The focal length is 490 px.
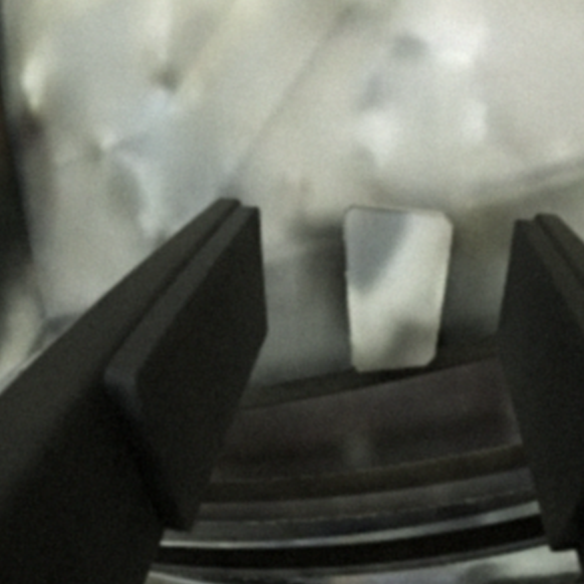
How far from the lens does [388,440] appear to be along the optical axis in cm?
10.4

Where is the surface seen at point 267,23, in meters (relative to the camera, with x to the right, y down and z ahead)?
(-0.008, -0.061, 0.102)

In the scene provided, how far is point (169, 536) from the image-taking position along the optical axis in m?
0.124

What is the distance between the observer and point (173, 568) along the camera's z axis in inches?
4.45

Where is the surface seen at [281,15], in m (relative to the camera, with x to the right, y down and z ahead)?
(-0.004, -0.063, 0.101)

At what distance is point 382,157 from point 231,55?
4.3 centimetres

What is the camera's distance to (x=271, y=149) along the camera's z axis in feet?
0.355

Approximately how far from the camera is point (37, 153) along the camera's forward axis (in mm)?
122

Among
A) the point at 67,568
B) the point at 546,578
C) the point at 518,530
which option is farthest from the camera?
the point at 546,578

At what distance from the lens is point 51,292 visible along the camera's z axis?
0.424 feet

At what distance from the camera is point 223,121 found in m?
0.109

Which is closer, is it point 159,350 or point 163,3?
point 159,350

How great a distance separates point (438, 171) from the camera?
10.2 cm

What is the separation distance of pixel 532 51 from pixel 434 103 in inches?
1.04

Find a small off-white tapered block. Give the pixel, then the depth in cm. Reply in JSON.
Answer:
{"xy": [392, 245], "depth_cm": 9.5}

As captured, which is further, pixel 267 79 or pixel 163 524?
pixel 267 79
